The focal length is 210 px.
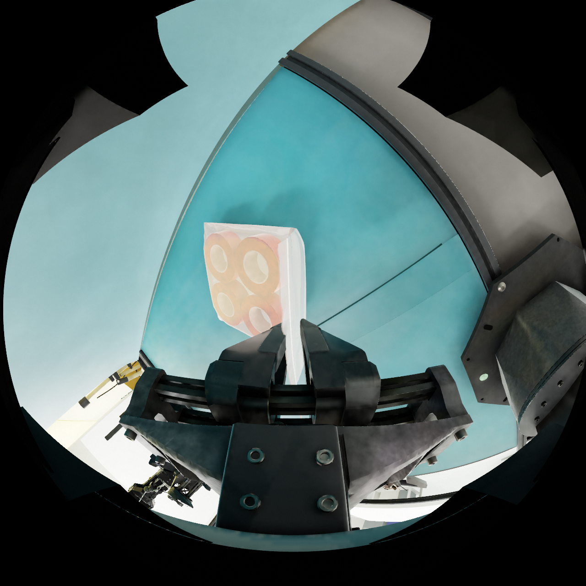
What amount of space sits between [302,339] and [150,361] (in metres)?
0.733

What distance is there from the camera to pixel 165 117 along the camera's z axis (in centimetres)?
12.1

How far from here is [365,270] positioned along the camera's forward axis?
193 millimetres

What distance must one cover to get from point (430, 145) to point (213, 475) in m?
0.239

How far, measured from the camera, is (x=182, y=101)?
0.117m

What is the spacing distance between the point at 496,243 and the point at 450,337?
10.8 centimetres

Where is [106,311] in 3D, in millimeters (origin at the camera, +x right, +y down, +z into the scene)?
(-366, 37, 303)

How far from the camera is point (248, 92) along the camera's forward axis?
0.470ft

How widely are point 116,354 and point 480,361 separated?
834mm

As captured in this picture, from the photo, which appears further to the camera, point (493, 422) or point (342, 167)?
point (493, 422)

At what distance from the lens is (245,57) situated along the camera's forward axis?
0.102 metres

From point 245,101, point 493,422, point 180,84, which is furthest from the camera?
point 493,422

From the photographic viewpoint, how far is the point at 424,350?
0.650 feet

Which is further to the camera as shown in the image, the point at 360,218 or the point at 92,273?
the point at 92,273

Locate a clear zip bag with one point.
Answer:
(247, 290)

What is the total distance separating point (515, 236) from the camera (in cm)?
11.6

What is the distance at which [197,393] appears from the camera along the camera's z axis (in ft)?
0.260

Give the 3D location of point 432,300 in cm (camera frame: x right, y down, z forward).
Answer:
(13.4, 0.7, 17.5)
